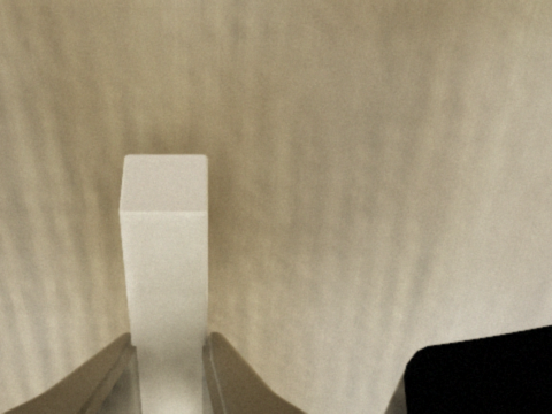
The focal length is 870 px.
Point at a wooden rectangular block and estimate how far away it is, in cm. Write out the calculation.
Position in the image: (165, 337)
Opposite edges: (125, 284), (208, 284)
Size in the image = 208 - 125 = 83 px
True size ≈ 1.0 cm
Depth = focal length × true size / size in the image = 870 × 1.0 / 83 = 10.5 cm
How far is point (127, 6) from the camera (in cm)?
11.2
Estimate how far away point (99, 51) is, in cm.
11.6
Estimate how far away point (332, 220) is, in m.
0.138
